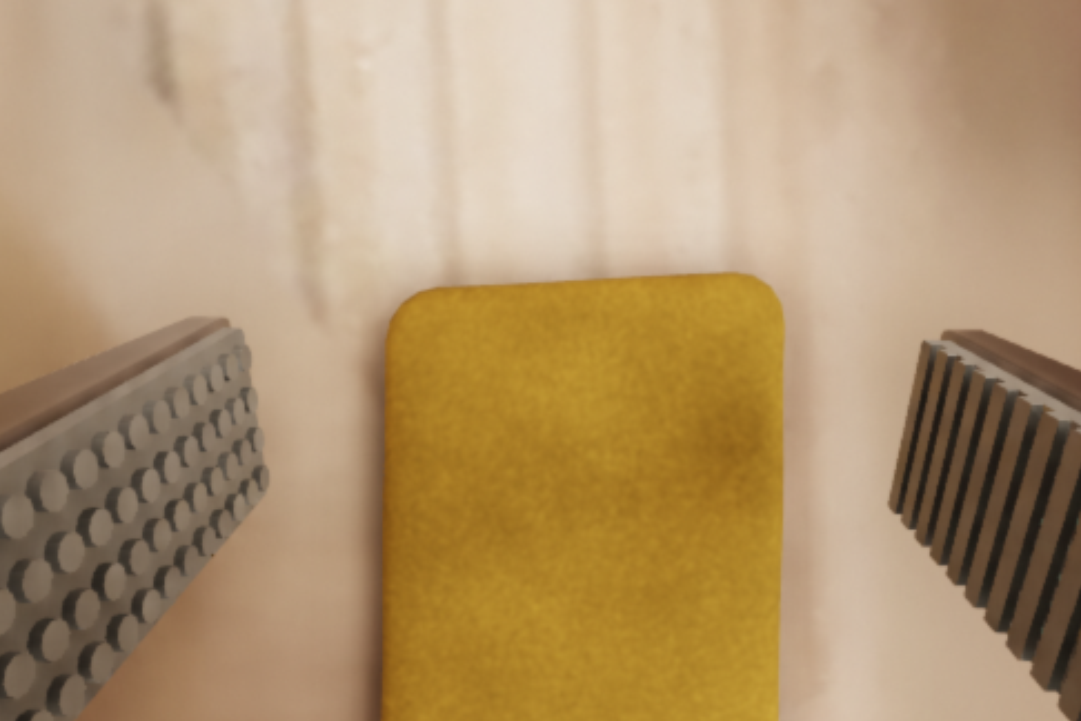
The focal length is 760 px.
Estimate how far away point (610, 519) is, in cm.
12.9
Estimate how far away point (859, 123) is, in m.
0.138
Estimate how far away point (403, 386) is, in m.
0.129
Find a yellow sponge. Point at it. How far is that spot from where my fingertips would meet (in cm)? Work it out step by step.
Where the fingertips would meet: pixel (581, 389), depth ≈ 10.5 cm
Yellow sponge: pixel (566, 644), depth ≈ 13.0 cm
Ahead = object depth - fingertip depth = 13.0 - 10.5 = 2.5 cm
Right of the fingertips ≈ -0.2 cm
Down from the fingertips ≈ 4.1 cm
Total distance = √(ahead² + right² + down²) = √(2.5² + (-0.2)² + 4.1²) = 4.8 cm
